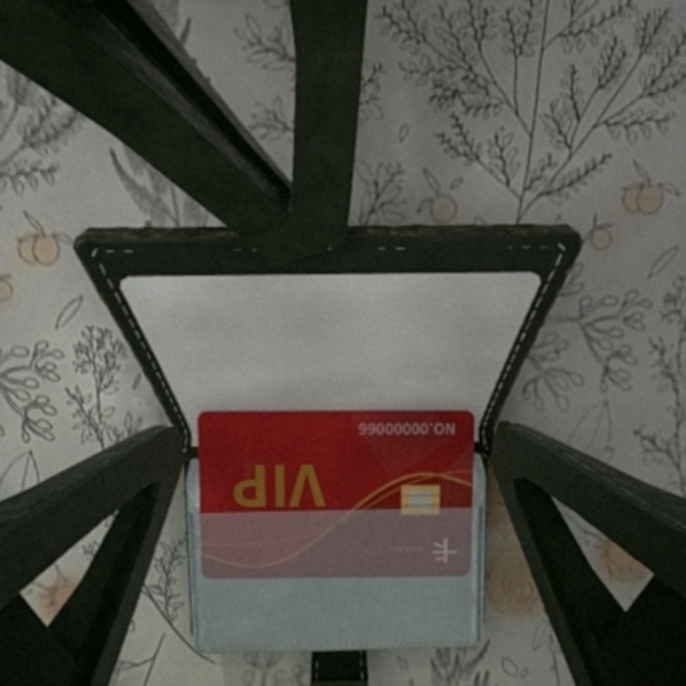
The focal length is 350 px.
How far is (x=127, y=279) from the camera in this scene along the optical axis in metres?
0.076

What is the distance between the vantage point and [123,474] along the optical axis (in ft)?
0.238

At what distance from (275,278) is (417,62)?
94 millimetres

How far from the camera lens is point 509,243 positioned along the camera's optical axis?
0.235 ft

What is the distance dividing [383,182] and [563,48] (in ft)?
0.236

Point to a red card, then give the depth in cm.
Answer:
(328, 441), 10.7 cm

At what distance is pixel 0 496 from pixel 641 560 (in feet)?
0.602

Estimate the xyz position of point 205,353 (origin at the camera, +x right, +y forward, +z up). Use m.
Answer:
(-0.036, 0.091, -0.003)

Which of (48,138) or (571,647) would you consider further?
(48,138)

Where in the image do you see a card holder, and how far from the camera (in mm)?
[386,574], 110 mm

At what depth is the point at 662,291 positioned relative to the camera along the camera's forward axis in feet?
0.394

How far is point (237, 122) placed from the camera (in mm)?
64

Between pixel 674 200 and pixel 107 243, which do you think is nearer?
pixel 107 243

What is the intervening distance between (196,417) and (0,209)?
96mm

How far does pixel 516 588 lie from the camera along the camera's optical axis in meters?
0.129

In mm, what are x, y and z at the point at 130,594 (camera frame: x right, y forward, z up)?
(-46, 76, -55)

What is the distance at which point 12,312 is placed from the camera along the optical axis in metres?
0.118

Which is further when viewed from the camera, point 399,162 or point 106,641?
point 399,162

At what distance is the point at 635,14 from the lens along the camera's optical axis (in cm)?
11.2
